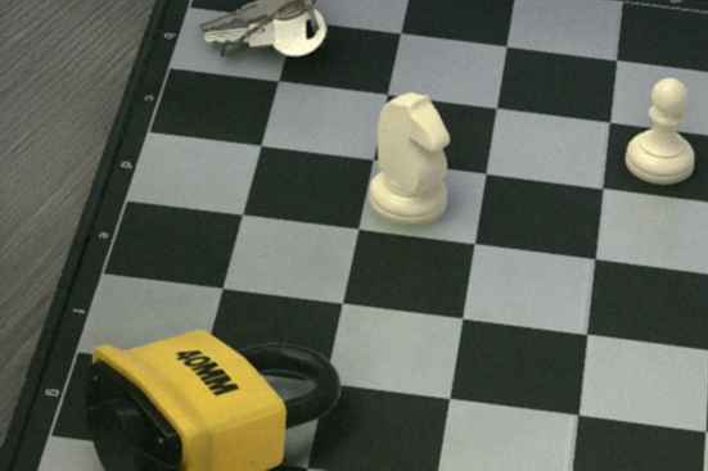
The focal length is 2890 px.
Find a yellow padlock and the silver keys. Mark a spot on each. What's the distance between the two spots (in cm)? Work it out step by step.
Yellow padlock: pixel (154, 397), depth ~ 75.4 cm
Silver keys: pixel (288, 21), depth ~ 93.5 cm
Offset across the image ~ 11.1 cm
Depth offset = 93.5 - 75.4 = 18.1 cm
Total distance = sqrt(offset across the image**2 + depth offset**2) = sqrt(11.1**2 + 18.1**2) = 21.2 cm
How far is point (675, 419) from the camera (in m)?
0.812
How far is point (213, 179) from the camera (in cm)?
88.1
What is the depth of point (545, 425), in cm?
80.5
